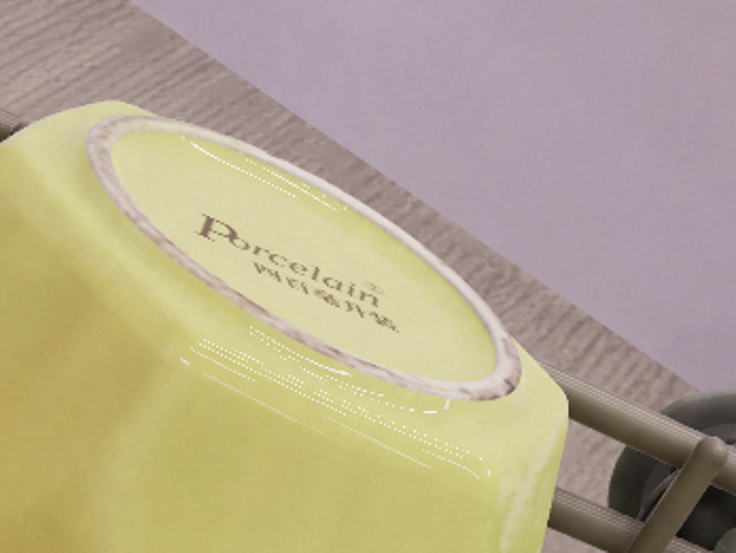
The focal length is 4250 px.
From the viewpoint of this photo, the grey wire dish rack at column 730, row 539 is 491 millimeters away.
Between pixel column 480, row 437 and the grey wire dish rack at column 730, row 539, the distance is 116 millimeters.
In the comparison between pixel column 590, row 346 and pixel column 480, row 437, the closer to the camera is pixel column 480, row 437.
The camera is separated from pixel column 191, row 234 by 387 millimeters.
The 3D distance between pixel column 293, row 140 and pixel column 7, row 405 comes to 407 millimeters.
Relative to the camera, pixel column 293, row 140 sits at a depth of 775 millimeters.
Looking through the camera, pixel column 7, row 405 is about 370 millimeters away.
